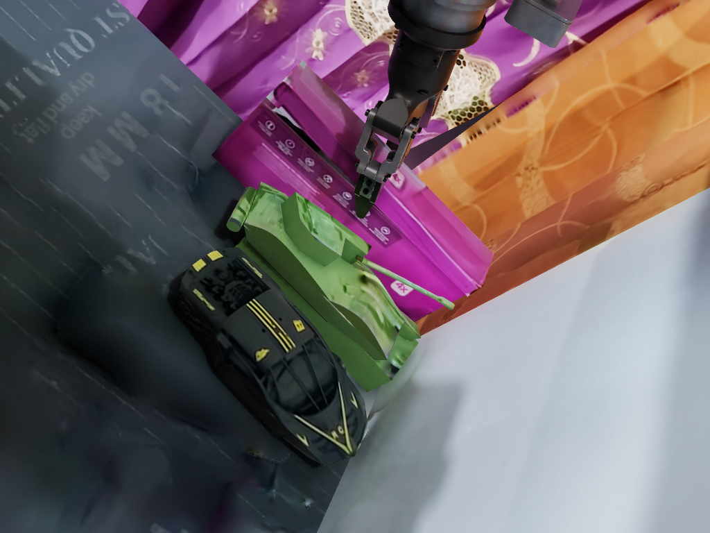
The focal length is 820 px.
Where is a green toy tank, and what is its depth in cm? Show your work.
Position in the image: (364, 336)
Edge pixels: (239, 200), (413, 350)
Apparent size = sqrt((413 - 239)**2 + (350 - 200)**2) = 230 px
Real size ~ 21.2 cm
Distance = focal length * real size / apparent size = 820 * 21.2 / 230 = 75.6 cm
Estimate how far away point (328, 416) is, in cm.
67.7
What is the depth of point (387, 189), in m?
0.696
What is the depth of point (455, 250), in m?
0.720
